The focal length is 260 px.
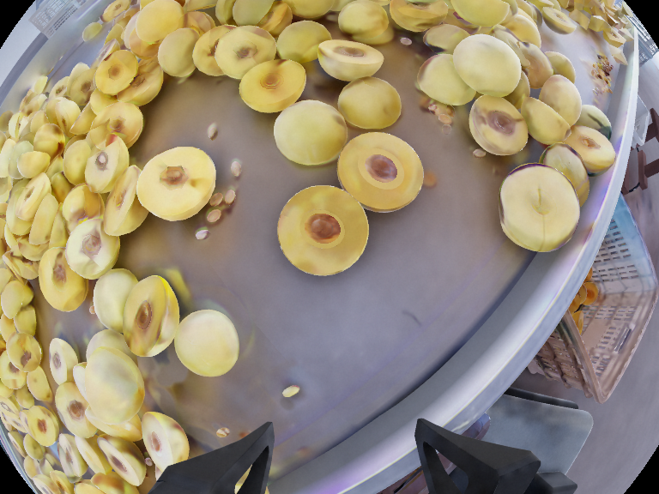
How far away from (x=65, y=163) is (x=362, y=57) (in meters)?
0.369

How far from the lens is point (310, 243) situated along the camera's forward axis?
0.180 meters

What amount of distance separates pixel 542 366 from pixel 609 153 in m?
0.532

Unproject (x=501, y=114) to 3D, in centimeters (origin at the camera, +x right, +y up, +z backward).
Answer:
(16.1, 12.4, -18.9)

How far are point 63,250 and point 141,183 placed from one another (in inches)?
5.53

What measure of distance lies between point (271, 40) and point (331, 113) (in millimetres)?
128

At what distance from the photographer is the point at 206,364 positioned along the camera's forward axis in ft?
0.567

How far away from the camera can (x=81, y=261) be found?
177mm

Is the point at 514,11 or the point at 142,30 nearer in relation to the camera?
the point at 514,11

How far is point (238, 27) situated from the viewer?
20.5 centimetres

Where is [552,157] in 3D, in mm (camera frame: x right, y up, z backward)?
(211, 85, -178)

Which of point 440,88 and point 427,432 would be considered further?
point 440,88

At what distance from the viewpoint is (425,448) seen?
104mm

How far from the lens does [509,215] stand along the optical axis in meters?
0.180

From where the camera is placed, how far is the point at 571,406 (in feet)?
1.314

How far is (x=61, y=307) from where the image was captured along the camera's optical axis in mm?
181

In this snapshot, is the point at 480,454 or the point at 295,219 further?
the point at 295,219
